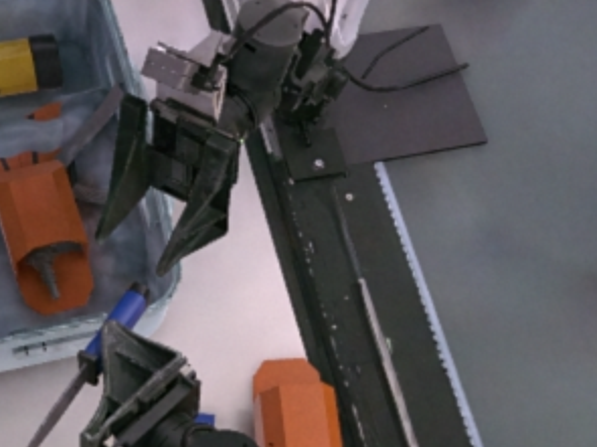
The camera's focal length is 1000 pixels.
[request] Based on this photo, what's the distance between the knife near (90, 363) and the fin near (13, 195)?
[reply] It's about 302 mm.
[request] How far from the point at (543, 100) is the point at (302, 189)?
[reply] It's about 356 mm.
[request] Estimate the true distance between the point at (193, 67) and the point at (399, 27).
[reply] About 591 mm apart.
